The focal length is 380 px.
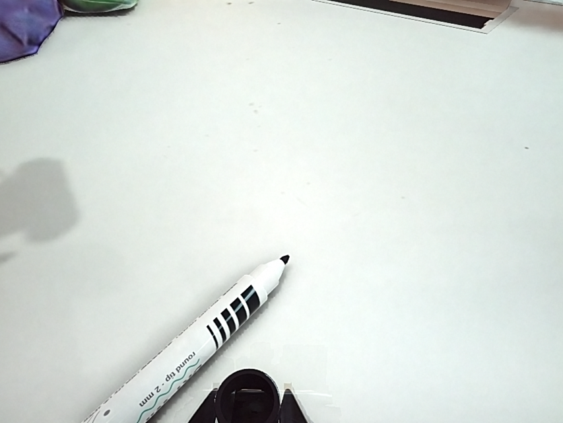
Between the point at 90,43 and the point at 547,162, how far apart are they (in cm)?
45.0

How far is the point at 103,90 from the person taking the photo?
332mm

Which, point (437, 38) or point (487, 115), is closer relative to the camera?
point (487, 115)

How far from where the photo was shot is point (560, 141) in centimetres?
25.8

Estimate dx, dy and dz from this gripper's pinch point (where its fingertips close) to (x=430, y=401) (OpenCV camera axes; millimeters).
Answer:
(62, 24, 41)

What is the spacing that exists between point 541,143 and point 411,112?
87mm

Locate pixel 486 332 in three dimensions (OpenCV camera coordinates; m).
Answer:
(0.085, 0.050, 0.159)

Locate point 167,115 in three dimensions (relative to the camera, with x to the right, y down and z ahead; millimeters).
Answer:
(-90, -76, 297)

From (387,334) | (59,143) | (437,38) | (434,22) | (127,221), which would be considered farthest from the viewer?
(434,22)

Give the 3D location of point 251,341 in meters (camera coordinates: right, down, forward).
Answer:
(-0.013, 0.054, 0.157)

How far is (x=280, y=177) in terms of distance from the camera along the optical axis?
23.7 cm

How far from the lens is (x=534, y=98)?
301mm

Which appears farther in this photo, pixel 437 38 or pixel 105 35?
pixel 105 35

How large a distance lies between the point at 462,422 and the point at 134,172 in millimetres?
217

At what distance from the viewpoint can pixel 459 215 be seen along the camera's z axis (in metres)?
0.209

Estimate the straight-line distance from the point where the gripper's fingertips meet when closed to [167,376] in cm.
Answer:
4.9

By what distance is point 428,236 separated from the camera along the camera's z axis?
7.81 inches

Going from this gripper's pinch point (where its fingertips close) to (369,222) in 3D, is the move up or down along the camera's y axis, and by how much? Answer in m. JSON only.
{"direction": "up", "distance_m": 0.039}

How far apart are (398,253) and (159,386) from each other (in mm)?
124

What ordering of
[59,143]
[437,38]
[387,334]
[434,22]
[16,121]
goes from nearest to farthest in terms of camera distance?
[387,334] < [59,143] < [16,121] < [437,38] < [434,22]

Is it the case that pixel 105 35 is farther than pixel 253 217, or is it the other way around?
pixel 105 35

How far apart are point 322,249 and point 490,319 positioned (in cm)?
7.9

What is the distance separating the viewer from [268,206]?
0.713 ft

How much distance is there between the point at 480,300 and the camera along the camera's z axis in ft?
0.558

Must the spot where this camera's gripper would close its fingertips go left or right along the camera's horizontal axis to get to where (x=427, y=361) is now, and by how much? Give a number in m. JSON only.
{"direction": "right", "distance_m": 0.065}

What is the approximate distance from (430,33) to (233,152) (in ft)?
0.950

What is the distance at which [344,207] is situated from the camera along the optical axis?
0.707 feet
